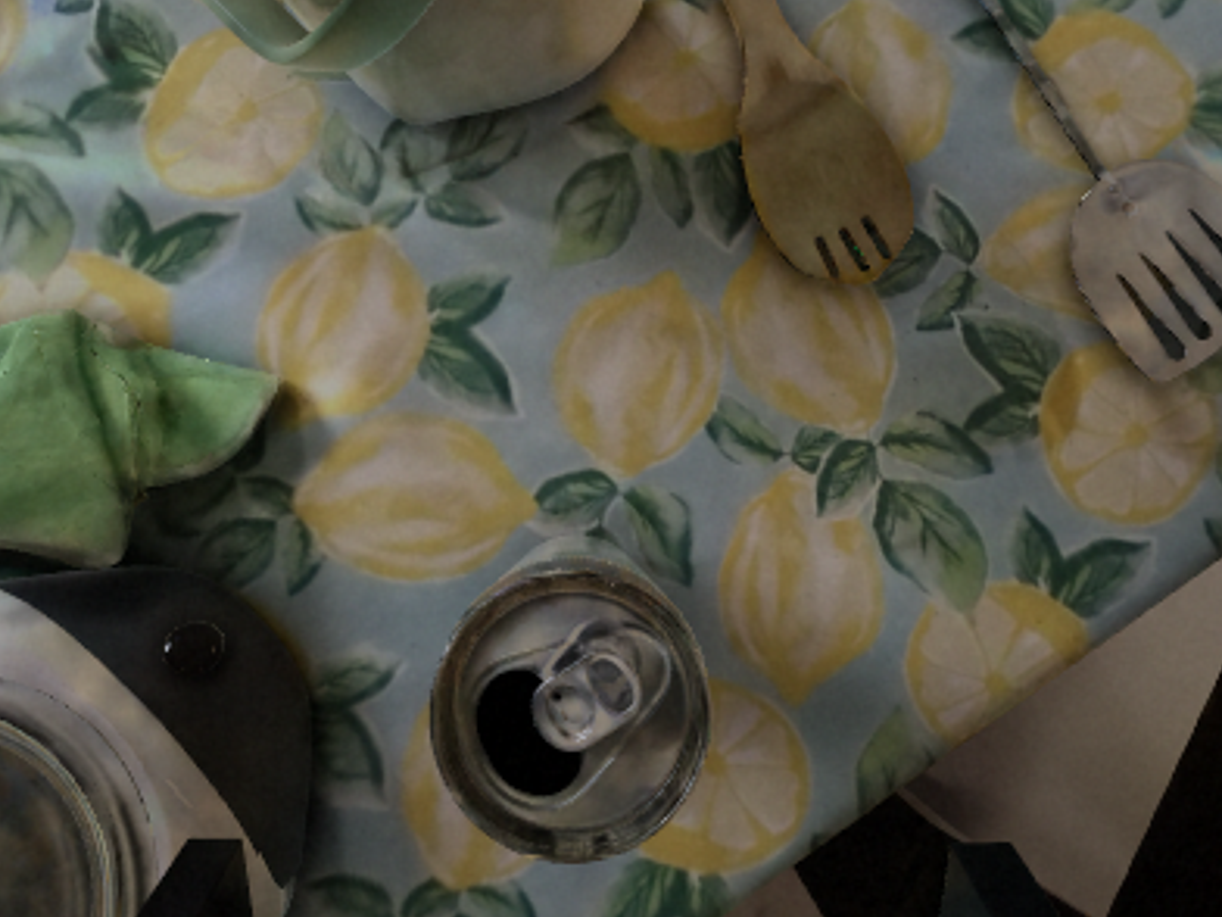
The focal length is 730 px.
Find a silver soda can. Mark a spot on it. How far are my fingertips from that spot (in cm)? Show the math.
Where the fingertips would meet: pixel (593, 827), depth ≈ 10.3 cm
Silver soda can: pixel (519, 709), depth ≈ 16.0 cm
Forward = object depth - fingertip depth = 16.0 - 10.3 = 5.7 cm
Right of the fingertips ≈ -1.6 cm
Down from the fingertips ≈ 0.6 cm
Straight-line distance = √(forward² + right² + down²) = √(5.7² + (-1.6)² + 0.6²) = 6.0 cm
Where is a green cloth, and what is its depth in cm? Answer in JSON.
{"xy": [82, 431], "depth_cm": 25.8}
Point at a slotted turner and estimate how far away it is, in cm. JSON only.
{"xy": [1145, 188], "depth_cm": 31.4}
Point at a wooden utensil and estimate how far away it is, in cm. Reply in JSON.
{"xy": [799, 129], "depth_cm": 31.2}
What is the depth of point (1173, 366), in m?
0.299
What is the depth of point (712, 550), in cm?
29.6
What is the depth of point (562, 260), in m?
0.309
